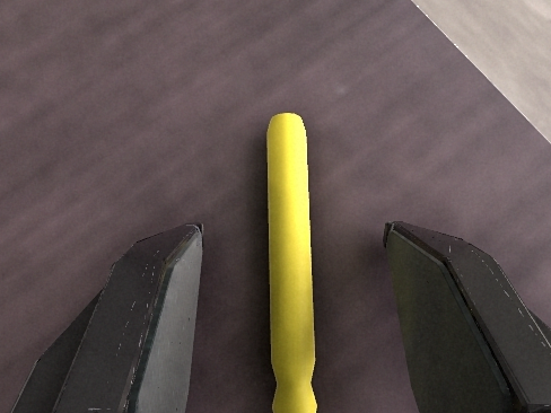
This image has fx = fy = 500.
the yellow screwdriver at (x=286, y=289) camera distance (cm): 9
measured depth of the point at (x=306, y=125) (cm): 11
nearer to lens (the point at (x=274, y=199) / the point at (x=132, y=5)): point at (x=274, y=199)
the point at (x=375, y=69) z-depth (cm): 12
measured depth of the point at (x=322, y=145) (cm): 11
